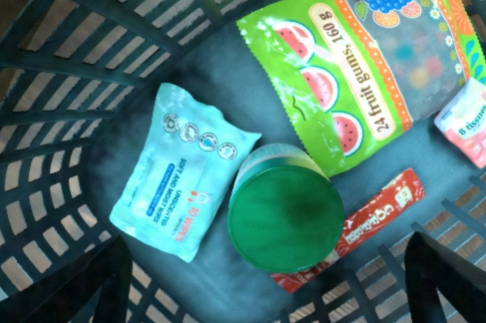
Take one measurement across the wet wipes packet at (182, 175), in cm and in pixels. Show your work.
Physical size ~ 7.1 cm
Edge pixels: (140, 153), (223, 198)
Size in the image = sqrt((223 - 140)**2 + (198 - 153)**2) = 94 px
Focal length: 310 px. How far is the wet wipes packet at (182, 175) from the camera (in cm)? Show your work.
Distance from the camera = focal length * physical size / size in the image = 310 * 7.1 / 94 = 23.4 cm
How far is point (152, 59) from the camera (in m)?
0.18
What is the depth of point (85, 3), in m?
0.09
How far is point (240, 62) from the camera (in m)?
0.22
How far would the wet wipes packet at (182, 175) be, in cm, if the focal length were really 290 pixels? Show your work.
Distance from the camera = focal length * physical size / size in the image = 290 * 7.1 / 94 = 21.9 cm
